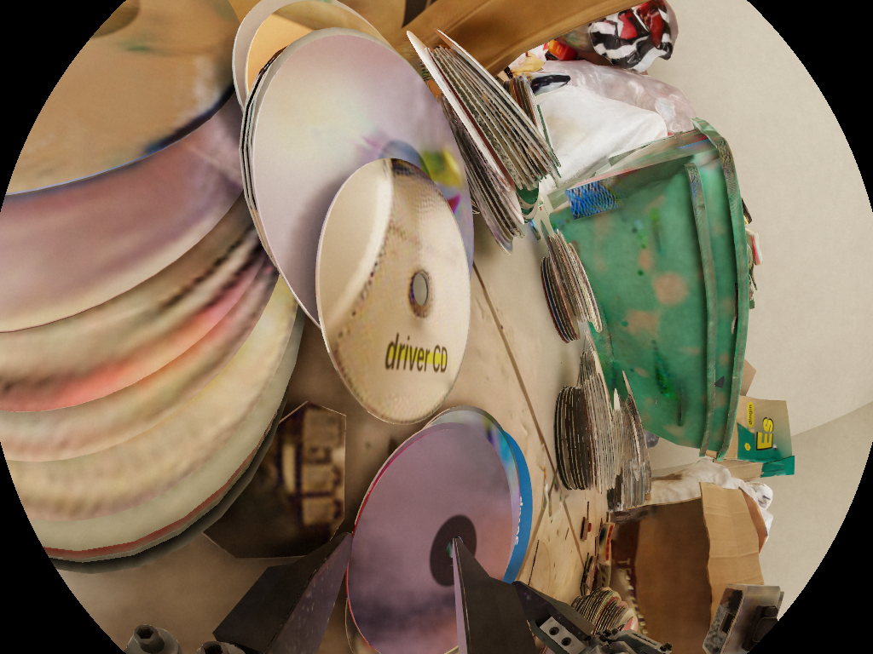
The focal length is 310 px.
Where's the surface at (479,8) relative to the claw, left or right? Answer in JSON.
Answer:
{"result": "right"}
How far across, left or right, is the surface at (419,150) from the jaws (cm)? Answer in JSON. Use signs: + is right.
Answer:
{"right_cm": 0.5}
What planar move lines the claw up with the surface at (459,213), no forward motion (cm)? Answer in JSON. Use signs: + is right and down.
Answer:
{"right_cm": 2.2, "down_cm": -12.7}
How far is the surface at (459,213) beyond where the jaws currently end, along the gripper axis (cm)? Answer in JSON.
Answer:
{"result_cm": 4.2}
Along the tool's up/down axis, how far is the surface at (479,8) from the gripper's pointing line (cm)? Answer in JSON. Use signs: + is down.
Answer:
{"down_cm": -29.5}
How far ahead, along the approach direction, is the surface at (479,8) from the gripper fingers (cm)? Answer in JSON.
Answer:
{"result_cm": 2.2}
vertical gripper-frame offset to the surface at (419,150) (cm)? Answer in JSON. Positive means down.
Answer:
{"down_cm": -13.8}
